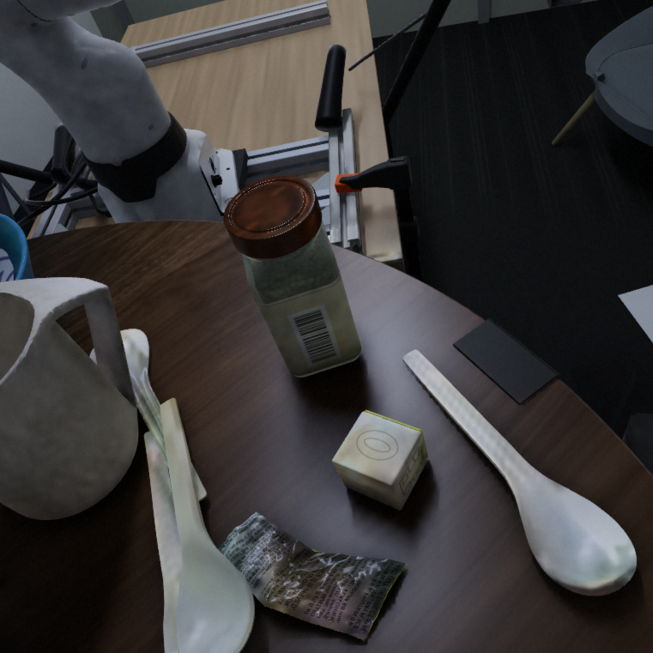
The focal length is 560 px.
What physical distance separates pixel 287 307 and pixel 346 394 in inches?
2.59

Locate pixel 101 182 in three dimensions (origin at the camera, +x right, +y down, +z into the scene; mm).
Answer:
(-267, -172, 666)

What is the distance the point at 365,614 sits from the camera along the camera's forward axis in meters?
0.234

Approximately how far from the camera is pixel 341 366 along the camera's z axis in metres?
0.320

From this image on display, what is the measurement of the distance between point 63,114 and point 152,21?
992 mm

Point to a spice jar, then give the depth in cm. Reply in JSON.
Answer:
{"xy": [315, 319], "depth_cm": 28.3}

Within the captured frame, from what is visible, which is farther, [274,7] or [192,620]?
[274,7]

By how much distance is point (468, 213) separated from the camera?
1.862 metres

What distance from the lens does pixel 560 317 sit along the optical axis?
60.18 inches

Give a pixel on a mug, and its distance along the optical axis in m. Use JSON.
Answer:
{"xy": [0, 434], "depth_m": 0.232}

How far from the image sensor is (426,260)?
1769 mm

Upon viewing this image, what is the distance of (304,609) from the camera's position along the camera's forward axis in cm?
23.6

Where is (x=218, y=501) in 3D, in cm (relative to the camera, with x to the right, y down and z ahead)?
(-5.5, 8.8, 28.5)

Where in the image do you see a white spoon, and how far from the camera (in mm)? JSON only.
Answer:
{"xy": [571, 519], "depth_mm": 240}

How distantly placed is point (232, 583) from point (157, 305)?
20.1 cm

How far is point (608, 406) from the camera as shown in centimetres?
134.4

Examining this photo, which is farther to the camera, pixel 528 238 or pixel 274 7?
pixel 528 238

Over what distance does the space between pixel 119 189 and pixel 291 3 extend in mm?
860

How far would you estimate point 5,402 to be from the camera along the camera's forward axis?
22.7 cm

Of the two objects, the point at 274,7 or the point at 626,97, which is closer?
the point at 274,7
